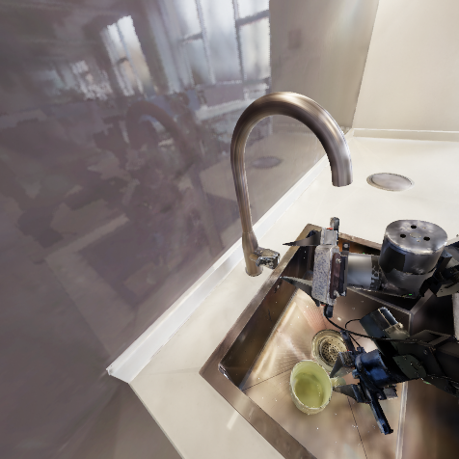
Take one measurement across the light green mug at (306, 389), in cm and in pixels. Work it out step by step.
True size ≈ 10.0 cm
Endpoints: (295, 404), (324, 369)
Apparent size = √((324 - 295)² + (404 - 369)²) = 45 px
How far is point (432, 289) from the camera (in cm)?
27.5
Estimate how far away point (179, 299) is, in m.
0.407
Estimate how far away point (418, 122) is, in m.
1.095
